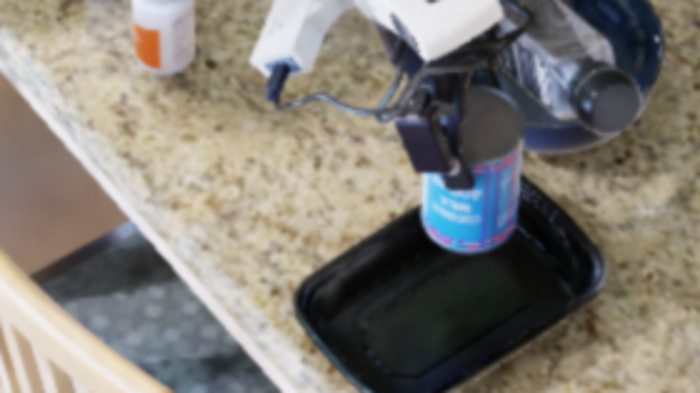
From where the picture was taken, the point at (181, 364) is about 10.2ft away.
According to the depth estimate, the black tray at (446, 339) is 8.9ft from the camera.
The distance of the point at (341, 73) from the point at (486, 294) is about 0.8ft.
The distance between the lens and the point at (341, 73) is 9.4ft.
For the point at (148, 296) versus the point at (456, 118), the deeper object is the point at (148, 296).
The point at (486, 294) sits 9.0ft from the camera.
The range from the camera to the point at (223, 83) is 9.4ft.
